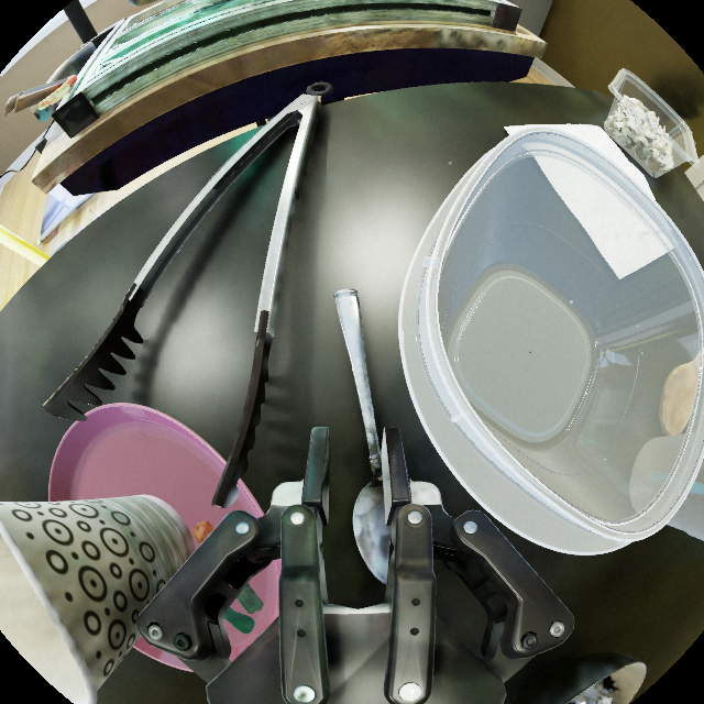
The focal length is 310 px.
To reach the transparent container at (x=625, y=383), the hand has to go right.
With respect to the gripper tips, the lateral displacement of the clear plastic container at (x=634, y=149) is 33.2 cm right.
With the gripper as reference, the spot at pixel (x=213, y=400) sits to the left.
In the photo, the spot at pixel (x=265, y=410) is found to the left of the gripper.
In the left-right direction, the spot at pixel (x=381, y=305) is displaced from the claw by 1.5 cm right.
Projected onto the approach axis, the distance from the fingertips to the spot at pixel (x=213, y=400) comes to 2.9 cm.
